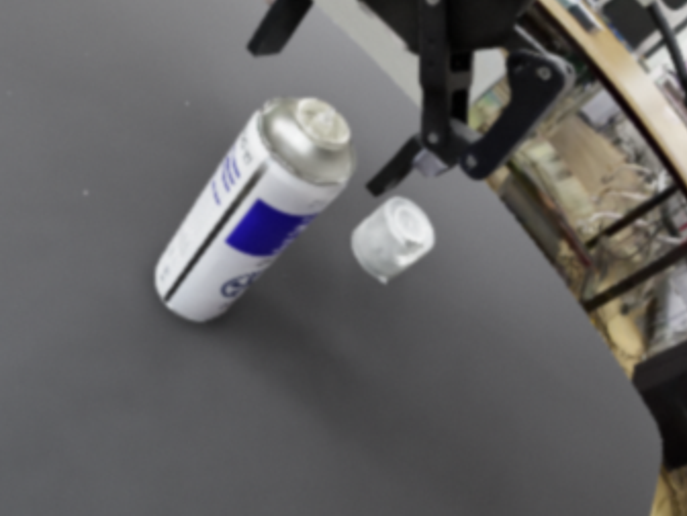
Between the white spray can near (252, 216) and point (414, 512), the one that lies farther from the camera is point (414, 512).
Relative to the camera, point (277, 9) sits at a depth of 242 mm.
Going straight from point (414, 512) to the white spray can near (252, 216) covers 275 mm.
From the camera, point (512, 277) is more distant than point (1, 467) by 395 mm.
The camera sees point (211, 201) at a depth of 298 mm.
